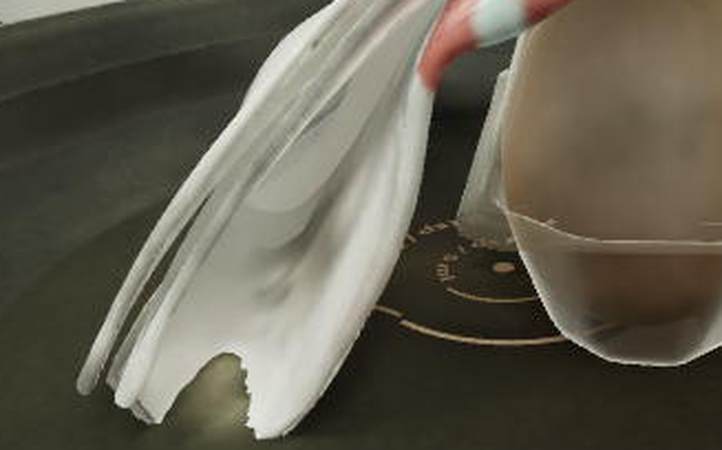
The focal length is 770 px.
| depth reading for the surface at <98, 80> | 0.243 m |
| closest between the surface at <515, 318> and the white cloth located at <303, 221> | The surface at <515, 318> |
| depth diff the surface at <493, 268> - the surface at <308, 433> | 0.046 m |
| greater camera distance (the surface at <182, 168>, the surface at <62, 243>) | The surface at <182, 168> |
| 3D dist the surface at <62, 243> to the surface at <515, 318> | 0.125 m |
